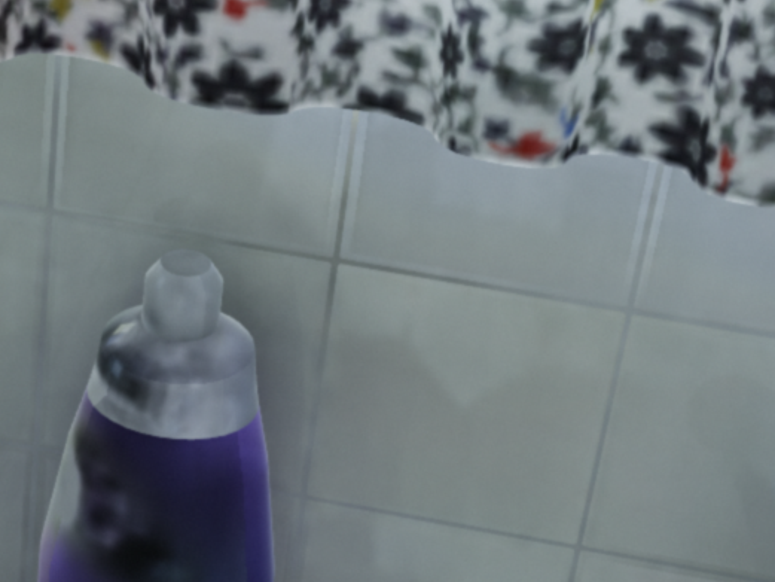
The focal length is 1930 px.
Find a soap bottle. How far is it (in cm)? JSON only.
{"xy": [192, 579], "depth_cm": 71.5}
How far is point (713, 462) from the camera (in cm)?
74.1
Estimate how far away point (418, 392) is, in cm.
74.8
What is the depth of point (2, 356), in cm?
77.2
